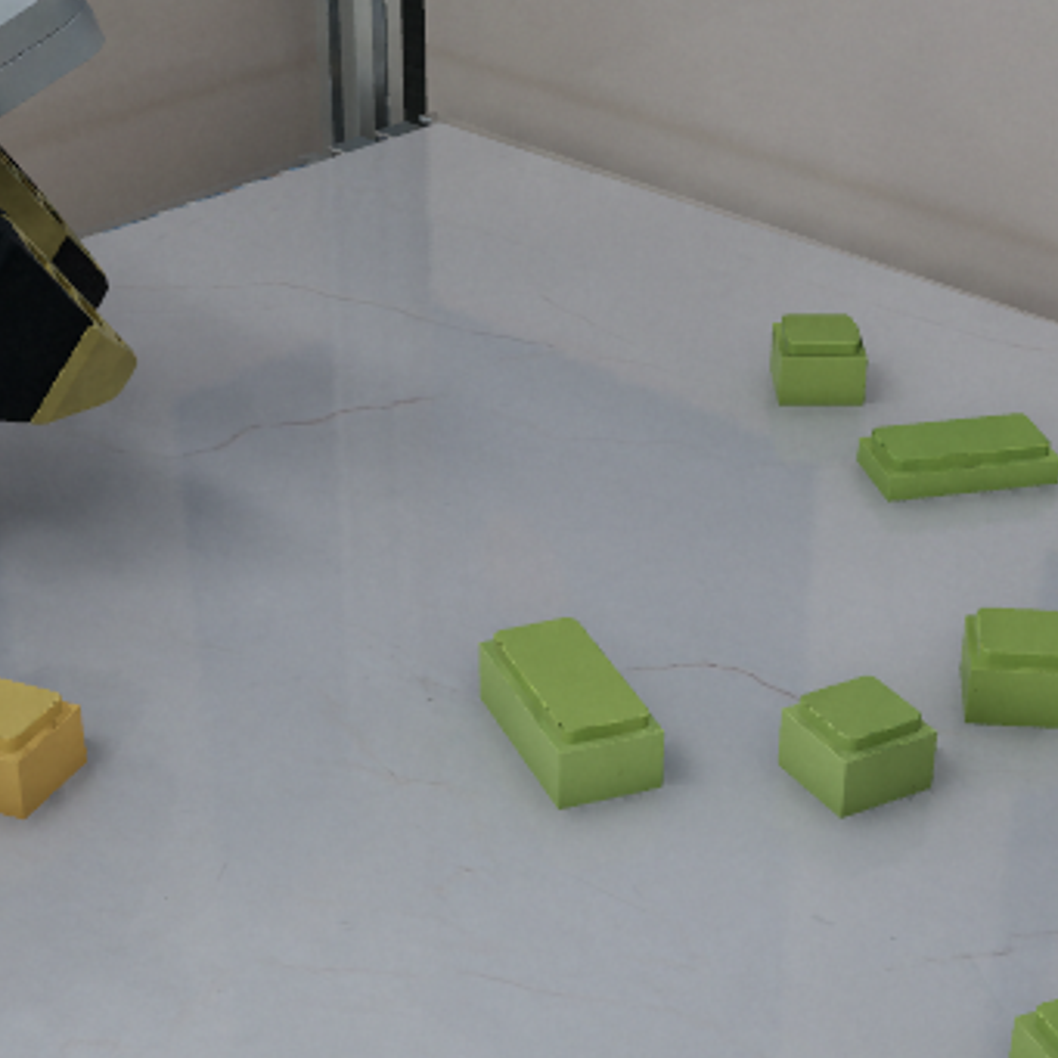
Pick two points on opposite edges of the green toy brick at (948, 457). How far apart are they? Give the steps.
Real span ~ 6.5 cm
Edge pixels: (863, 466), (1051, 447)
Apparent span = sqrt((1051 - 863)**2 + (466 - 447)**2) = 189 px
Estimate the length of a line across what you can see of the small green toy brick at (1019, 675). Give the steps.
Real span ~ 3.6 cm
Edge pixels: (1019, 608), (1019, 726)
Apparent span = 726 - 608 = 118 px
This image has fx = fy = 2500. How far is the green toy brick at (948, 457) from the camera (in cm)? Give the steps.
Distance = focal length * real span / apparent span = 2500 * 6.5 / 189 = 86.0 cm
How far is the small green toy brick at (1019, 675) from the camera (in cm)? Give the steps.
Distance = focal length * real span / apparent span = 2500 * 3.6 / 118 = 76.3 cm
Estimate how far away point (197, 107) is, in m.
1.154
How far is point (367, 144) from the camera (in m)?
1.171
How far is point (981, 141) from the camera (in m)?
1.025
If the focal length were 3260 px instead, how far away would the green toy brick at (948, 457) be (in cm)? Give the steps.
Distance = focal length * real span / apparent span = 3260 * 6.5 / 189 = 112.1 cm
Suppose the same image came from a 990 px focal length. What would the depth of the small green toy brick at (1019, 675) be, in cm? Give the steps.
Distance = focal length * real span / apparent span = 990 * 3.6 / 118 = 30.2 cm
